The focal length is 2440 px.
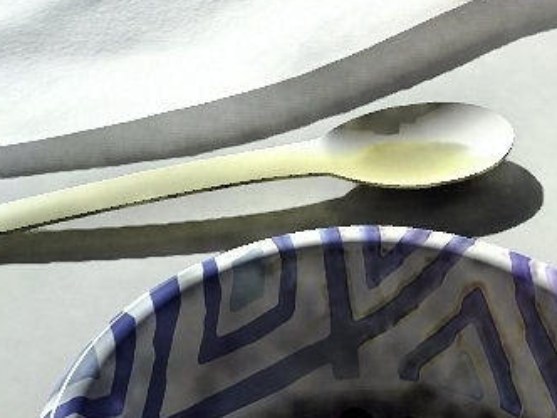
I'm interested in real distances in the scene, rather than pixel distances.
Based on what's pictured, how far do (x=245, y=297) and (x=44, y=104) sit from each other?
129 millimetres

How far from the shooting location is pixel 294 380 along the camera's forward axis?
0.59 meters

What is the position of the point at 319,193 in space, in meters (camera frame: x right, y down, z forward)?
(0.011, -0.004, 0.655)

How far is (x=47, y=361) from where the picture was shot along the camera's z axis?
0.61 m

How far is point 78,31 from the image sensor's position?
0.71 metres

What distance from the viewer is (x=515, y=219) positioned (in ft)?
2.12

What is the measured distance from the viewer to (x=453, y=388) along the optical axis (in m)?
0.59

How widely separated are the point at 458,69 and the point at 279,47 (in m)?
0.05

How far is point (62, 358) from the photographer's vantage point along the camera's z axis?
60.9 centimetres

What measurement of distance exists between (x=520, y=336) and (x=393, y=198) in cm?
8.9

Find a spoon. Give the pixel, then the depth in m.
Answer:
[418,156], 0.663 m

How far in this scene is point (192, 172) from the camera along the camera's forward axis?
0.65 metres

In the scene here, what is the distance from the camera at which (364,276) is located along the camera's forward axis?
22.97 inches

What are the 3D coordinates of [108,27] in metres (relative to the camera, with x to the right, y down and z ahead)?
(-0.049, -0.052, 0.710)

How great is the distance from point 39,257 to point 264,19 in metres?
0.12
